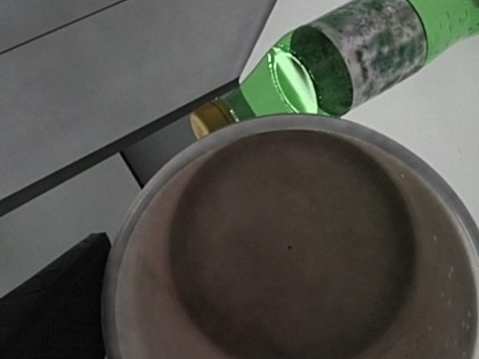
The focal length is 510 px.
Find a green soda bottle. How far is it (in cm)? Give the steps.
Pixel: (297, 80)
Opposite edges: (351, 0), (395, 85)
Apparent size = sqrt((395 - 351)**2 + (85 - 0)**2) = 96 px
Actual size ~ 5.9 cm
Distance from the camera = focal length * actual size / apparent size = 510 * 5.9 / 96 = 31.3 cm
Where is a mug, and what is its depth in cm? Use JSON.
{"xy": [378, 339], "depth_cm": 17.8}
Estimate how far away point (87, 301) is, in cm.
10.4
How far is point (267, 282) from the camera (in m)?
0.19
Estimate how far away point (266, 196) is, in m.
0.19
